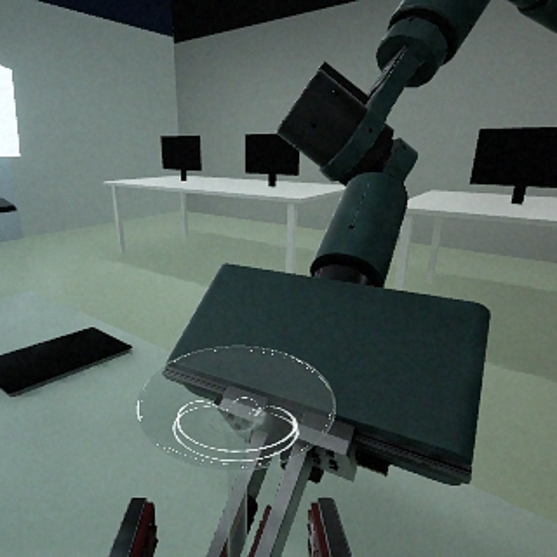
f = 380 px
Does the ray from the fingers go within 1 in of the clear stemmed glass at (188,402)?
No.

how far left or right do the fingers have to go to be in line with the point at (270,536)
Right: 0.6 in.

Would the gripper still be short of the point at (442,416) after advancing 0.6 in in the direction it points?
Yes.

Where does the point at (423,449) sit relative to the end effector, in its frame, along all three axes?
Right: 3.0 in, then up: 0.0 in, then forward: 1.3 in.

What planar nudge makes the fingers point straight at the point at (442,416)?
Right: 3.3 in, then up: 0.5 in.

